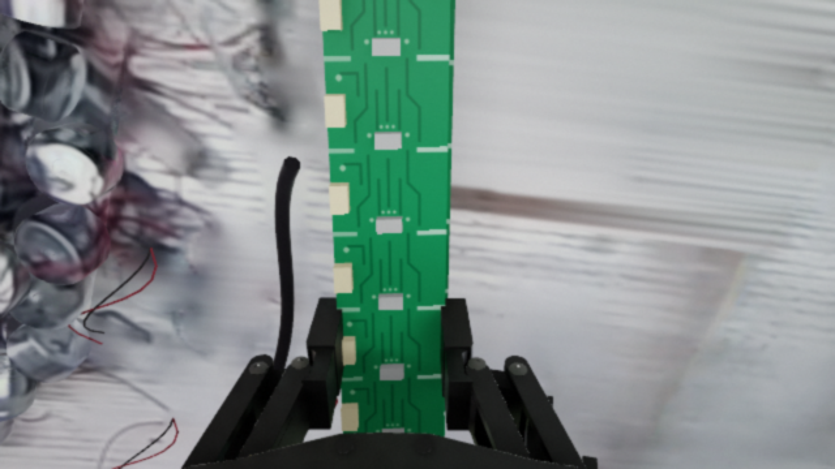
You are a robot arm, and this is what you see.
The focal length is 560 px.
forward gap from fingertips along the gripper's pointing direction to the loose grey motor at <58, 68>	3.5cm
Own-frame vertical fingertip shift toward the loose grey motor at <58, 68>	Up
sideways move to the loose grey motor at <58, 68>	Left 9.6cm
